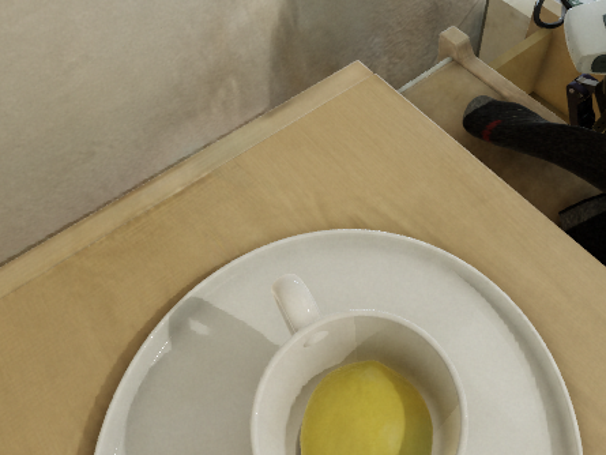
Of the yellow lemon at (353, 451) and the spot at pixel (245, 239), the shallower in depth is the yellow lemon at (353, 451).
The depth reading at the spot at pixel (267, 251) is 396 millimeters.
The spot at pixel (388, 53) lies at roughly 690 millimeters from the camera.
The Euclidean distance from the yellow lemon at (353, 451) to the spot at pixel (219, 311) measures 150 millimeters.
